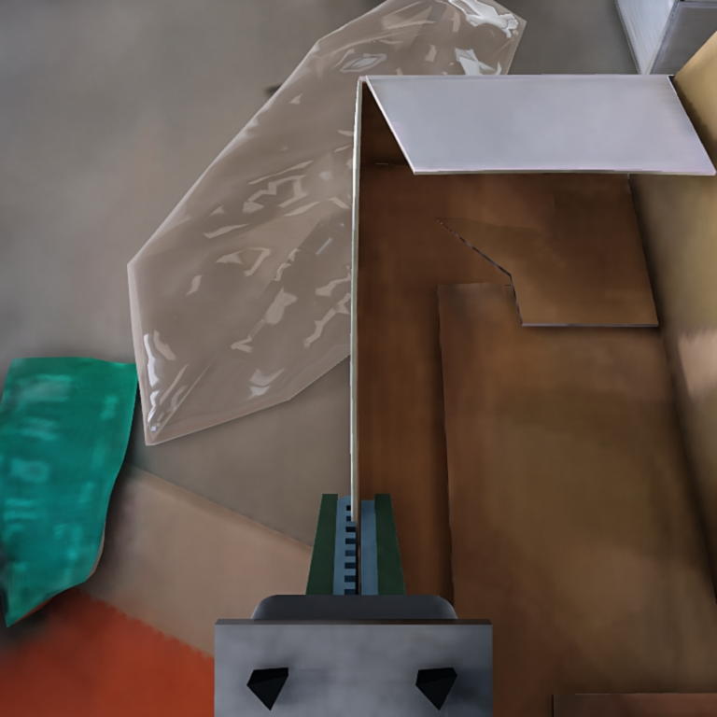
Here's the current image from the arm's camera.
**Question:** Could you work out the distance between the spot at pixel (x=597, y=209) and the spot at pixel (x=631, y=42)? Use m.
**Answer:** I get 0.116 m.

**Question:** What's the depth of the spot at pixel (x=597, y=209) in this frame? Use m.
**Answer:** Roughly 0.259 m from the viewpoint.

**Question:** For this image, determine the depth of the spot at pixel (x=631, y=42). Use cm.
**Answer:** Somewhere near 33.5 cm.

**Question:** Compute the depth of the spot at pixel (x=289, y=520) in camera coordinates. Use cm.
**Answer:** Its depth is about 25.1 cm.

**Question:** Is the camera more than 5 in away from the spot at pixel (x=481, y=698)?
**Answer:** Nope.

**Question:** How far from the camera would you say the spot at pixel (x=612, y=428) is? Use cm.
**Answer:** It's 22.5 cm away.

